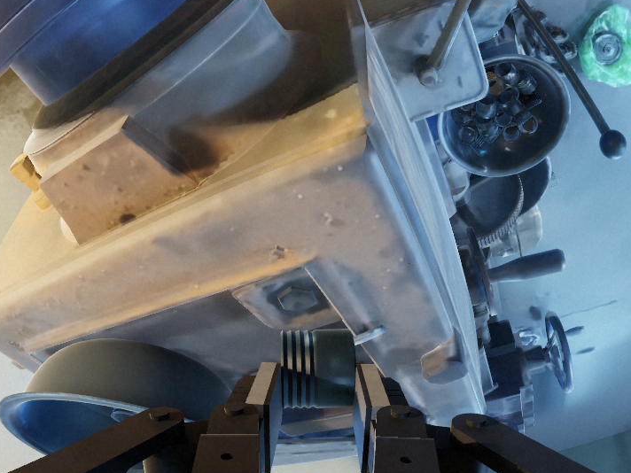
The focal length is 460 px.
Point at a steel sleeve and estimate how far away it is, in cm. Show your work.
Pixel: (308, 353)
Opposite edges: (317, 329), (319, 408)
Size in the image = √((319 - 317)² + (408 - 329)²) = 79 px
Actual size ≈ 2.8 cm
Distance from the camera = focal length · actual size / size in the image = 460 · 2.8 / 79 = 16.3 cm
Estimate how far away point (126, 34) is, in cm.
20.0
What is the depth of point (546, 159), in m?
1.151
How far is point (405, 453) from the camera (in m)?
0.081
